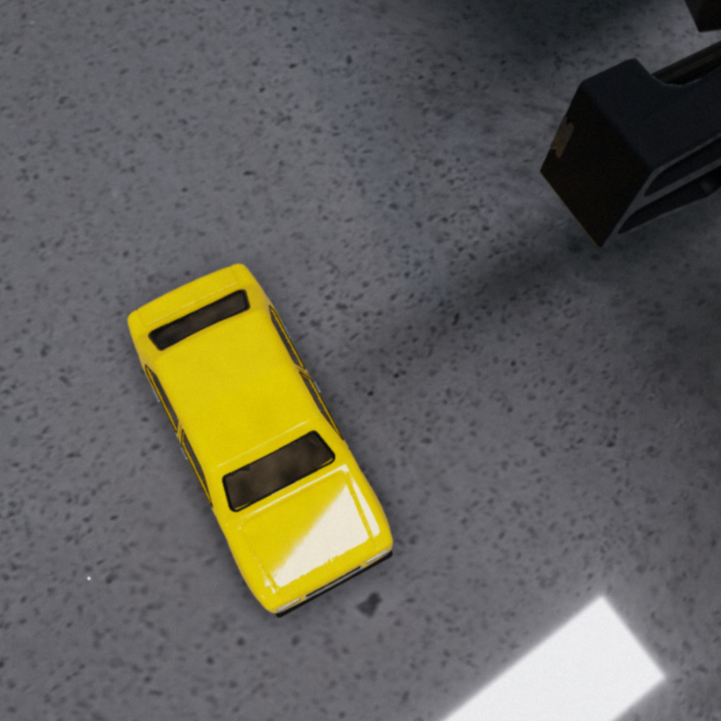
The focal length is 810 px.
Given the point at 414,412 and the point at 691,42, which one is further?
the point at 691,42

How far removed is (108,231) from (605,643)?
21.7 cm

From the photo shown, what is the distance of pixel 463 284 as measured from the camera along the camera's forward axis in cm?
28.4

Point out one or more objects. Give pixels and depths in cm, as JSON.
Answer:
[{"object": "yellow toy car", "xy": [220, 344], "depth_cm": 23.5}]

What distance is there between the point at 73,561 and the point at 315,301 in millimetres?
115

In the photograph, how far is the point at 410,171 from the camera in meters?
0.300

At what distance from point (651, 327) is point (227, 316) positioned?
0.145 m

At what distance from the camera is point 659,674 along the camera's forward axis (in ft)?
0.791

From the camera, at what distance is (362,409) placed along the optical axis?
26.9 centimetres

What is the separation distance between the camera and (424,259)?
28.8cm

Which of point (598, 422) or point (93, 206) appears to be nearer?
point (598, 422)

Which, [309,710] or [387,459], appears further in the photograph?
[387,459]

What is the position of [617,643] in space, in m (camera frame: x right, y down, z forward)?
(0.079, 0.087, 0.244)

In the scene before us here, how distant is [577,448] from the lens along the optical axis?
265mm

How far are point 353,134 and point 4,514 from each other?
0.179m

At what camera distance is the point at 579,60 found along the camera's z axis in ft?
1.036

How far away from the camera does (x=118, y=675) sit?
0.794 feet

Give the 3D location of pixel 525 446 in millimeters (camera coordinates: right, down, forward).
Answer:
(54, 28, 265)
